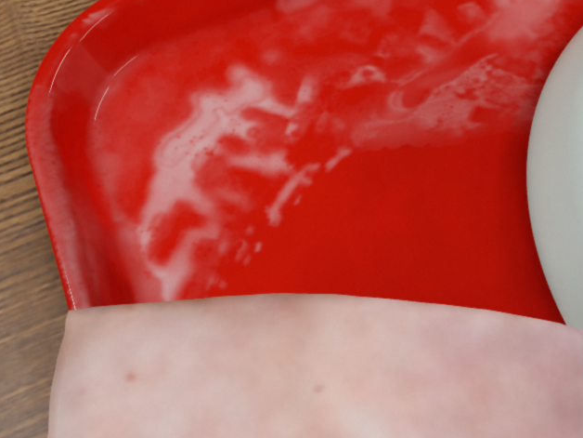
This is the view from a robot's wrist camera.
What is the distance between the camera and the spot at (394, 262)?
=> Approx. 20 cm
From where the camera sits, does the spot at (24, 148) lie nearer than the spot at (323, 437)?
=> No
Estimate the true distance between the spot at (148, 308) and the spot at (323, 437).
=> Approx. 2 cm
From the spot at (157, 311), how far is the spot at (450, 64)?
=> Approx. 17 cm
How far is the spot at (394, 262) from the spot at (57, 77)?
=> Approx. 11 cm
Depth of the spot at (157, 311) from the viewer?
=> Approx. 8 cm
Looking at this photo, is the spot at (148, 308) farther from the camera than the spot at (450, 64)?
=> No
